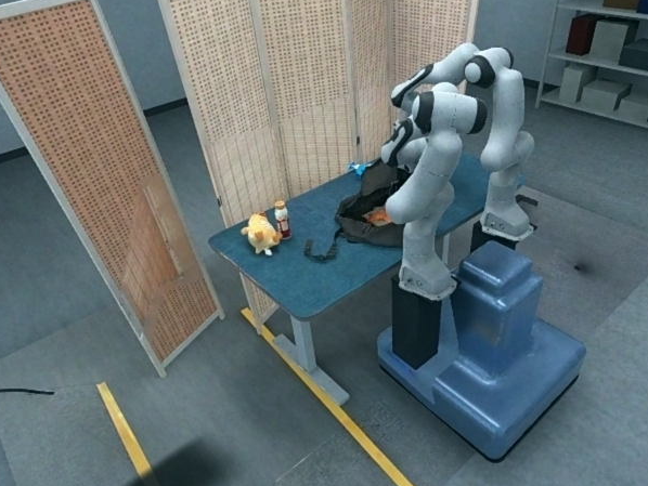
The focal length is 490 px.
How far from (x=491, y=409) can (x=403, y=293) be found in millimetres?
569

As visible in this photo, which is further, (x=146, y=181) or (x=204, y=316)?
(x=204, y=316)

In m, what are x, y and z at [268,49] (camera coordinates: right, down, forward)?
(-0.242, -0.851, 2.198)

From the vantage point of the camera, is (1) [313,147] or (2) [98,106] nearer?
(2) [98,106]

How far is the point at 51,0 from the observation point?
175.7cm

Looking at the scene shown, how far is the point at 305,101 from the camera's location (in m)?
2.377

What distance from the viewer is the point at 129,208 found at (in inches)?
85.62

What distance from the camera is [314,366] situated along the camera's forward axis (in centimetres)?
242.7

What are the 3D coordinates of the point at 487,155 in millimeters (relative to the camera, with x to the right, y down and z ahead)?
(612, -328, 1809)

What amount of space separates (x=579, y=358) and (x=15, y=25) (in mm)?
2440

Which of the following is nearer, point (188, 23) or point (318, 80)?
point (188, 23)

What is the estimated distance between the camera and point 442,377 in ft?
6.492

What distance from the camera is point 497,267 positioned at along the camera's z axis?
1790 millimetres

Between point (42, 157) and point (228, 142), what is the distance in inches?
27.15

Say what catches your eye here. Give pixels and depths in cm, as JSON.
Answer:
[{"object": "yellow plush toy", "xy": [260, 232], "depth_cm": 198.8}]

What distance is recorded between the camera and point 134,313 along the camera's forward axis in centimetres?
230.2

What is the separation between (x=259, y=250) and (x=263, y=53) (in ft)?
2.891

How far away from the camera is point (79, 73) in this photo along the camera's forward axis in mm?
1887
